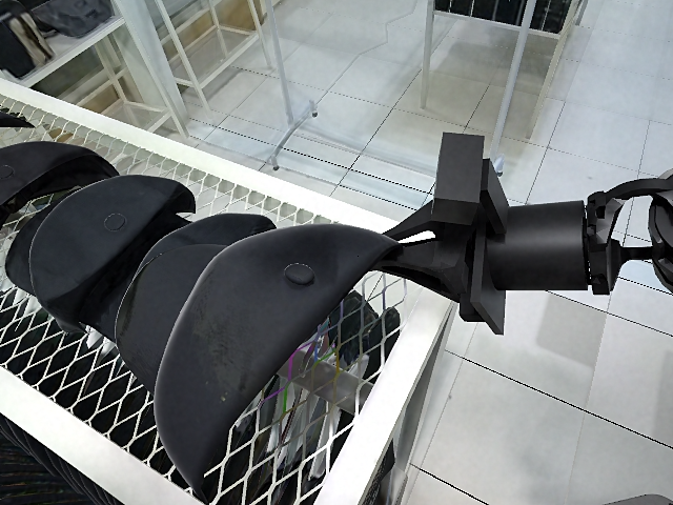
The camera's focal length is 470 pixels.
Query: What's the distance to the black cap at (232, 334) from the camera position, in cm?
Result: 22.5
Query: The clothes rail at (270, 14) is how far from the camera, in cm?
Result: 186.3
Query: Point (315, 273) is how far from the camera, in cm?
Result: 25.7
